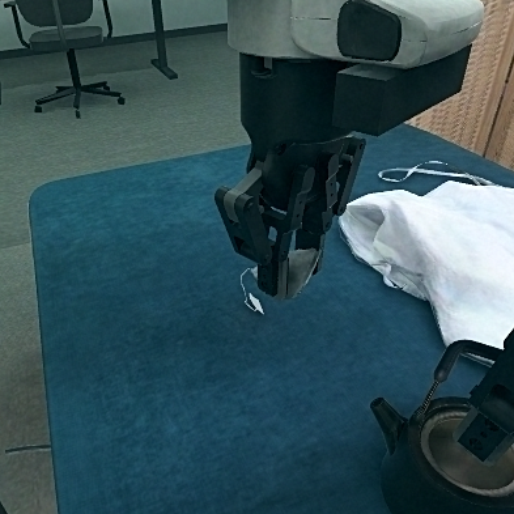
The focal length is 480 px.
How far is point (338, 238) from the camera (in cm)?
60.6
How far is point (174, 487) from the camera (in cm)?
35.1
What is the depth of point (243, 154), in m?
0.834
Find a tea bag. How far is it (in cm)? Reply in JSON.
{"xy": [305, 262], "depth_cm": 36.8}
